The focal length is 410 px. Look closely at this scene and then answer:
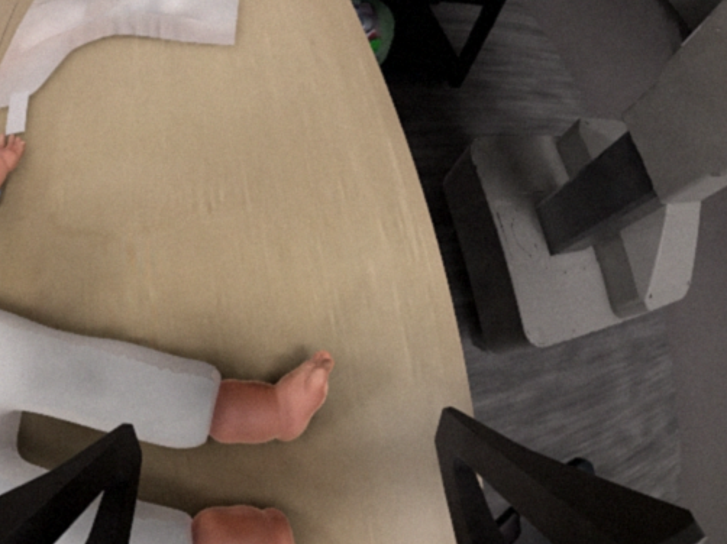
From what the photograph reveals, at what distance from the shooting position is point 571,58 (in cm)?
147.9

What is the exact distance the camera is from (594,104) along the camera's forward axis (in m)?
1.415

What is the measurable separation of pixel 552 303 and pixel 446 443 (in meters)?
0.827

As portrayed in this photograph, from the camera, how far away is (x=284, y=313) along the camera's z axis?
0.262m

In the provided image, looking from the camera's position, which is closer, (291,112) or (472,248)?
(291,112)

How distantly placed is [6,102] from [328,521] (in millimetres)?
469

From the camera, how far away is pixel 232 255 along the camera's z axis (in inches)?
10.46

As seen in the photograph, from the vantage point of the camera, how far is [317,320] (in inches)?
10.42

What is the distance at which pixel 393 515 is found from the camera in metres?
0.239

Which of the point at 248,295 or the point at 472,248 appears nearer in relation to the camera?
the point at 248,295

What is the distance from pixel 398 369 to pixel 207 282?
0.463 feet

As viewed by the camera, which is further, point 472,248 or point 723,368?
point 723,368

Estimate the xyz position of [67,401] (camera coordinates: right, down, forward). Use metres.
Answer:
(-0.149, 0.067, 0.160)

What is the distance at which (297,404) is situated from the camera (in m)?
0.217

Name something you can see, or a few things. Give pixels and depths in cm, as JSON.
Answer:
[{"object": "white diaper", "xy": [73, 0], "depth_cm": 30.5}]

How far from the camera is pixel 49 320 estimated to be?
0.227 m

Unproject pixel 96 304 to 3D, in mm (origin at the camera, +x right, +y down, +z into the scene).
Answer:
(-184, 22, 238)

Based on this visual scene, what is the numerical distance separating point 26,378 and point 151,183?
0.172 metres
